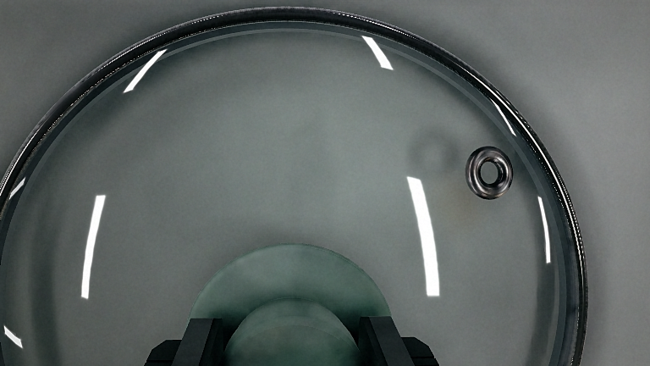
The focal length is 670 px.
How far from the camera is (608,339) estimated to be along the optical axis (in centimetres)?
19.4

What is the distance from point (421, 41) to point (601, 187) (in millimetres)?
68

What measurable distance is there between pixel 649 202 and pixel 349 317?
0.311 feet

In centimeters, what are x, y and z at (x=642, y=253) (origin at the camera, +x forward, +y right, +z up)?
(19.0, 9.0, -2.0)

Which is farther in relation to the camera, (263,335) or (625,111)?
(625,111)

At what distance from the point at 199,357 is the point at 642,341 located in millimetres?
135

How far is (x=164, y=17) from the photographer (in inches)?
6.72

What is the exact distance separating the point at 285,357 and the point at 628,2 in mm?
128

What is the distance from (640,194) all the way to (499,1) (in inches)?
2.63

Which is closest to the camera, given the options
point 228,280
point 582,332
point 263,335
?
point 263,335

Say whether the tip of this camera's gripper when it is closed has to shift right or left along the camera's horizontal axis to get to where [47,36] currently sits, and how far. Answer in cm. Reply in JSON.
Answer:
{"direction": "left", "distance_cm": 6.3}

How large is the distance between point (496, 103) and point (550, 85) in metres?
0.02

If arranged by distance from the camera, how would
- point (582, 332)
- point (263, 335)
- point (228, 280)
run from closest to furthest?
point (263, 335)
point (228, 280)
point (582, 332)

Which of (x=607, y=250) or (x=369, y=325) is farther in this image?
(x=607, y=250)

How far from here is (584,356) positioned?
0.637ft

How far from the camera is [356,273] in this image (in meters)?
0.15

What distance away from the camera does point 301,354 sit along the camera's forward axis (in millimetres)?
133

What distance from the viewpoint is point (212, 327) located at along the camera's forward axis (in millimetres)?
142

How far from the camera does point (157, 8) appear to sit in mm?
170

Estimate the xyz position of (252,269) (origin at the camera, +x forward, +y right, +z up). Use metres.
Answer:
(0.153, -0.016, -0.020)

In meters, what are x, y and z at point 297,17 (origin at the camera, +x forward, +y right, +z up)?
(0.160, -0.007, 0.040)

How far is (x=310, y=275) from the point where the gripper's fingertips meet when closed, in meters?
0.02

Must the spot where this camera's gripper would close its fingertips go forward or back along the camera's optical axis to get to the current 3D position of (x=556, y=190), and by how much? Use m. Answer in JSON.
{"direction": "forward", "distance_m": 0.024}

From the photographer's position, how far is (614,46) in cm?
17.9

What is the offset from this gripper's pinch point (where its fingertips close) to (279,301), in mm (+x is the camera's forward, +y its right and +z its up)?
(2, -3, 15)

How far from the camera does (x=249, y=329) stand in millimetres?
135

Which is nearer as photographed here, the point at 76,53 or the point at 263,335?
the point at 263,335
